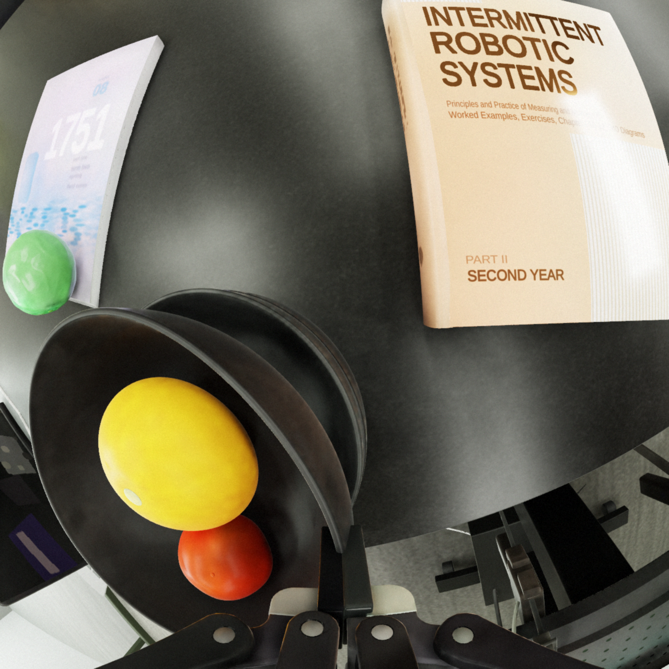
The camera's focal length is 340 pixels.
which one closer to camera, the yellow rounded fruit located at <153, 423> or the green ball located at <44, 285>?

The yellow rounded fruit.

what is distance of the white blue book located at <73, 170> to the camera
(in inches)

9.9 in.

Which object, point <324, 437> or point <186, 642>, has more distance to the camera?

Point <324, 437>.

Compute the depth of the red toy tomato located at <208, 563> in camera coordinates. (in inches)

4.9 in.

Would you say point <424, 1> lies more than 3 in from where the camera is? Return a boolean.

True

